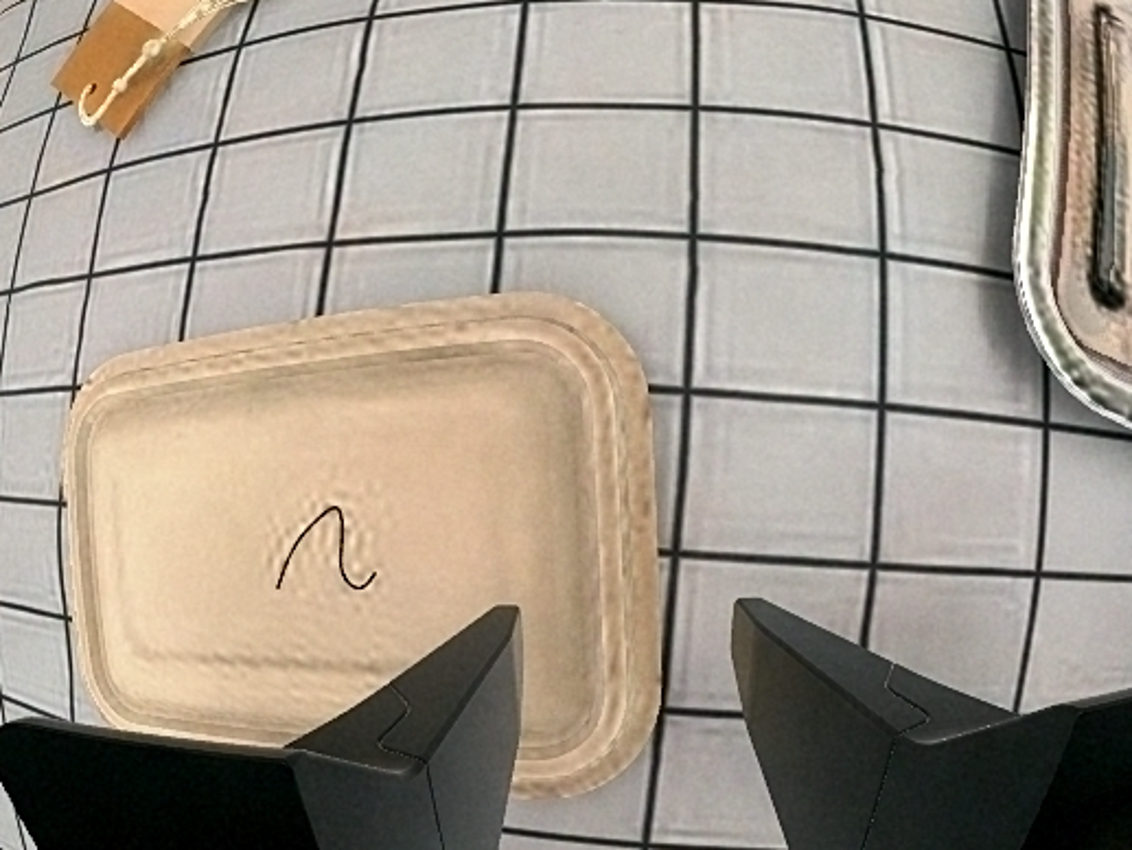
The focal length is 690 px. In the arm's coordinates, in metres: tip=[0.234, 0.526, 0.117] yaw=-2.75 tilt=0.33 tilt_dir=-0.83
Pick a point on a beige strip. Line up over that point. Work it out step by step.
Beige strip: at (149, 23)
Where the gripper would land: (636, 591)
Error right in the picture ≈ -0.162 m
Error up in the picture ≈ 0.197 m
Picture right, in the arm's axes = (cos(yaw), sin(yaw)) = (cos(-2.75), sin(-2.75)) = (-0.924, -0.382)
Picture up, in the arm's axes = (-sin(yaw), cos(yaw)) = (0.382, -0.924)
Move = error right * picture right + error up * picture up = -0.162 * (-0.924, -0.382) + 0.197 * (0.382, -0.924) = (0.225, -0.120) m
New position = tip + move = (0.234, 0.526) + (0.225, -0.120) = (0.459, 0.406) m
Distance to move = sqrt(0.225^2 + (-0.120)^2) = 0.255 m
Already lined up (within 0.02 m)? 0.255 >= 0.02, so no
